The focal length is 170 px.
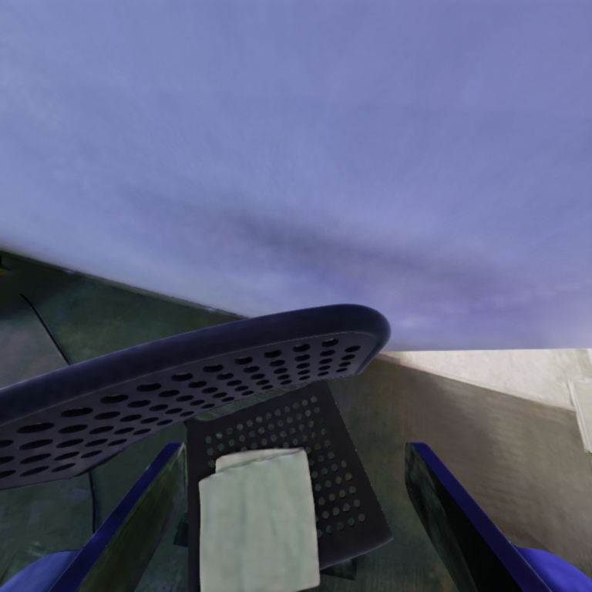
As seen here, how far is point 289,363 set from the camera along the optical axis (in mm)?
162

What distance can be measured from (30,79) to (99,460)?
332 mm

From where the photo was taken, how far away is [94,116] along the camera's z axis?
110 millimetres

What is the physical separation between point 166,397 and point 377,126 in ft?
0.766

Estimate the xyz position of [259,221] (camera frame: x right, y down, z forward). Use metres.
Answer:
(-0.035, -0.070, 0.163)

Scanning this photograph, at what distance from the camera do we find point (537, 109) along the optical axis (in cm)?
6.5

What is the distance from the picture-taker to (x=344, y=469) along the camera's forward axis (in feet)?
1.192

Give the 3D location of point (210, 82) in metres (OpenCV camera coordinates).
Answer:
(-0.040, -0.100, 0.081)

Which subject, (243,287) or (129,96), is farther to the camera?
(243,287)

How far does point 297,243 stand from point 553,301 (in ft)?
0.813

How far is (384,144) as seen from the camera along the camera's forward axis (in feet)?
0.283

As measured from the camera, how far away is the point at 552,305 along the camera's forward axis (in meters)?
0.167

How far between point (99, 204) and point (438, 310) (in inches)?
17.88

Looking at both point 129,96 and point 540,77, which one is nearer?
point 540,77

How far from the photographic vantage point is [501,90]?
0.063 meters

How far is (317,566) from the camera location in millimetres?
309

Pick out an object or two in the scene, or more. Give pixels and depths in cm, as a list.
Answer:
- cloth (277, 525): 32.5 cm
- black chair (29, 398): 9.9 cm
